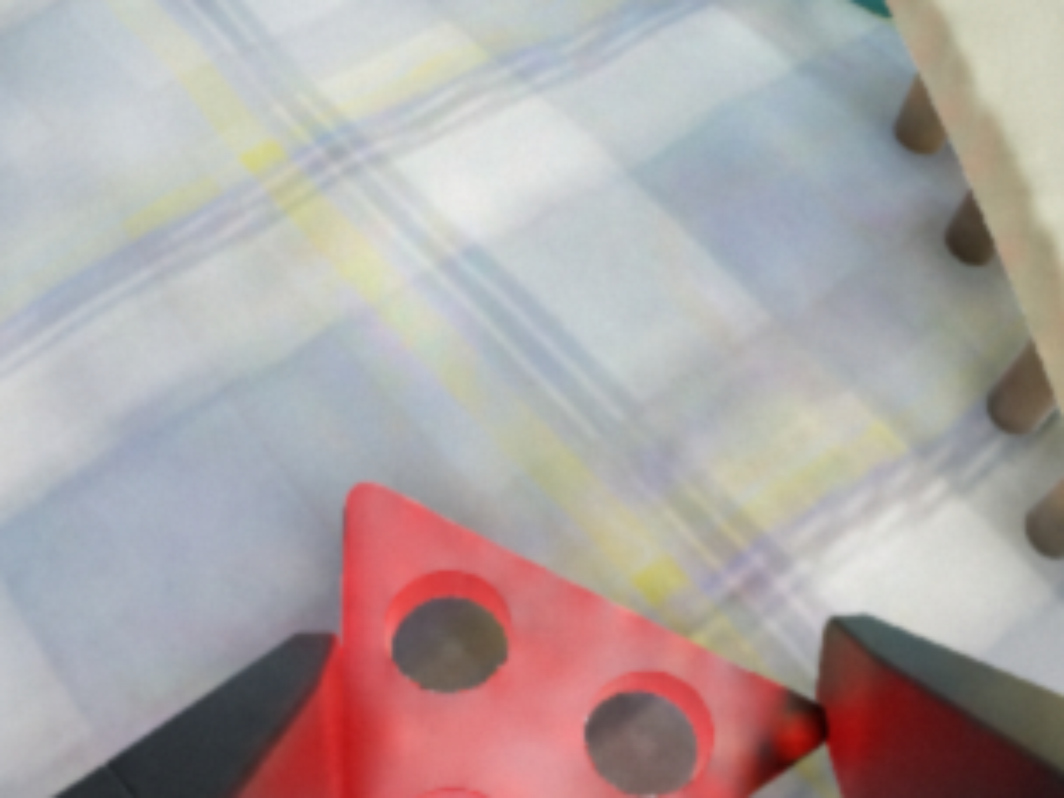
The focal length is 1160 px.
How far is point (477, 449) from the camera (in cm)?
15.2
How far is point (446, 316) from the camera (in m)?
0.162
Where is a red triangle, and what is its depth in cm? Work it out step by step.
Position in the image: (393, 558)
Edges: (343, 756), (808, 756)
Size in pixels = 808 - 343 = 465 px
Real size ≈ 4.4 cm
Depth = focal length * real size / size in pixels = 1160 * 4.4 / 465 = 11.0 cm
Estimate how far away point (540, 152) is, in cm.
17.9
